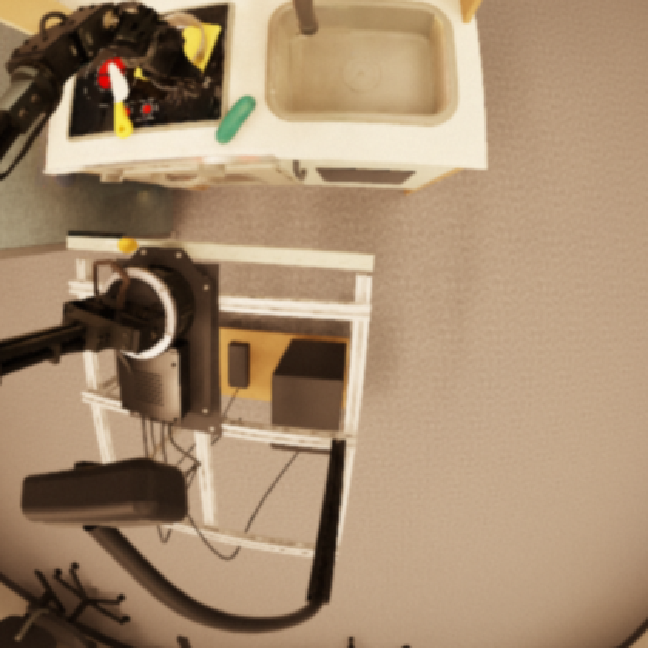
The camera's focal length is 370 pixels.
By my estimate, the toy oven door at (158, 175) is 0.575m from the camera.
Point (145, 372) and point (414, 486) sit about 1.150m from each other.
Point (155, 580) and the green rounded cylinder at (230, 131) differ in depth, and the closer of them is point (155, 580).
From where the picture was taken, the toy knife at (116, 77) is about 0.387m away.
By my estimate, point (156, 508) is 0.107m from the camera.
The depth offset of point (414, 486) relative to point (187, 523) is 0.671m.
The real-world distance between point (155, 580) and the green rounded cylinder at (230, 131) is approximately 0.439m.
